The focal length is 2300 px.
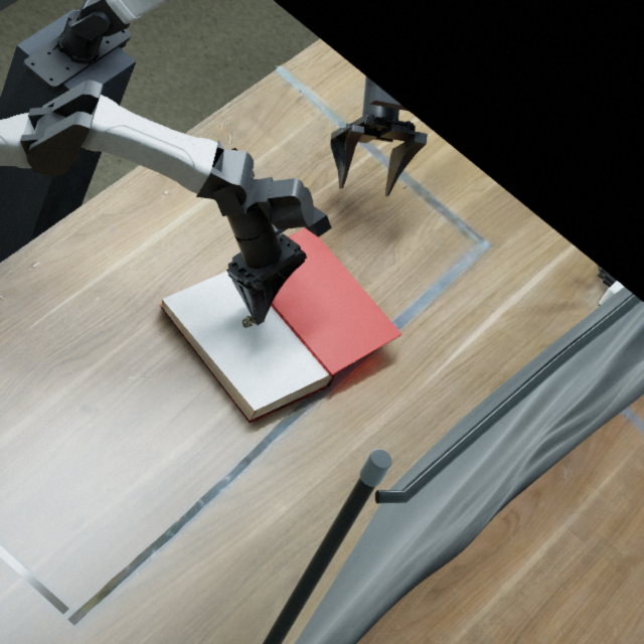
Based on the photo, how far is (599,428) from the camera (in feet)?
12.009

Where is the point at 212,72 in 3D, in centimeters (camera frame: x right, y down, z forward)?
(-23.9, -54.6, 502.9)

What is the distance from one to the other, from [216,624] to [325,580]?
7.37 inches

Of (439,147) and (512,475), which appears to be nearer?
(512,475)

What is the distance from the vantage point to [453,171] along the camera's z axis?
3825 mm

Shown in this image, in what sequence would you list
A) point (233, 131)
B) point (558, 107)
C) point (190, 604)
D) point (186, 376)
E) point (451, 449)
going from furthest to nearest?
1. point (233, 131)
2. point (186, 376)
3. point (190, 604)
4. point (451, 449)
5. point (558, 107)

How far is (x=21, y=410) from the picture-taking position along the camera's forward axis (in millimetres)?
3256

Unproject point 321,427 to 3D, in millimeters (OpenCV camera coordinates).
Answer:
(-1, 156, 3412)

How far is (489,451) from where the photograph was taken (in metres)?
2.755

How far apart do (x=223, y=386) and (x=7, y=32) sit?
175.1 cm

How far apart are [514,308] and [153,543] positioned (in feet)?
2.635

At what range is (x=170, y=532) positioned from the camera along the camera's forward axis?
321.3 cm

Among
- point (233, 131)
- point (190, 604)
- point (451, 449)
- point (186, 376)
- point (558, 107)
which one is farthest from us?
point (233, 131)

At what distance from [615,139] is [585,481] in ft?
7.243

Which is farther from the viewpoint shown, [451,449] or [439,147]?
[439,147]

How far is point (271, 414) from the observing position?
339.6 cm

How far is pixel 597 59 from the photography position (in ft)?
4.795

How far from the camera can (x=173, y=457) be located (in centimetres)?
329.2

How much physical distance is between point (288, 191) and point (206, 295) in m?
0.282

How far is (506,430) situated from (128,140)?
0.770 meters

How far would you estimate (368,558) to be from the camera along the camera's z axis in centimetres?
254.6

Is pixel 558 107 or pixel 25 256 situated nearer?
pixel 558 107

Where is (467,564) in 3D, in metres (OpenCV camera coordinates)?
(0.216, 0.360, 3.418)
